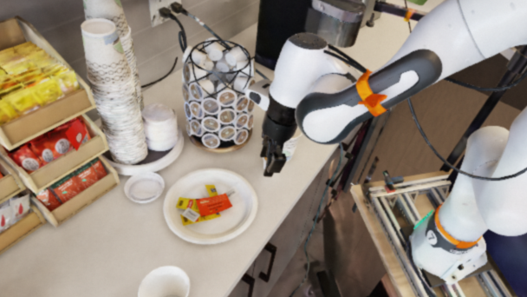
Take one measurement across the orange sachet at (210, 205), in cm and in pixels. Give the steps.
Actual span ≈ 8.0 cm
Opposite edges: (198, 208), (230, 201)
Apparent span = sqrt((230 - 198)^2 + (208 - 201)^2) = 33 px
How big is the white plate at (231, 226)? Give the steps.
Actual span ≈ 22.7 cm
Opposite edges: (162, 206), (257, 206)
Apparent span = 257 - 162 = 95 px
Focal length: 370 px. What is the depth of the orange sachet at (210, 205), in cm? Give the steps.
Distance from the camera = focal length * actual span / apparent span = 370 * 8.0 / 33 = 89.7 cm
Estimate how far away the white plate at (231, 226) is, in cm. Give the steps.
Distance from the camera = focal length * actual span / apparent span = 370 * 22.7 / 95 = 88.4 cm
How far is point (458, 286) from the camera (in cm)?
95.3
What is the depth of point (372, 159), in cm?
238.6
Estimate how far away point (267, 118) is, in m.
0.769
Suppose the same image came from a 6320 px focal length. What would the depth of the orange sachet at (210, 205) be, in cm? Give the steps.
Distance from the camera = focal length * actual span / apparent span = 6320 * 8.0 / 33 = 1532.1 cm
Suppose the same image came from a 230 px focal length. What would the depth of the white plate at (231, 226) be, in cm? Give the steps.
Distance from the camera = focal length * actual span / apparent span = 230 * 22.7 / 95 = 55.0 cm
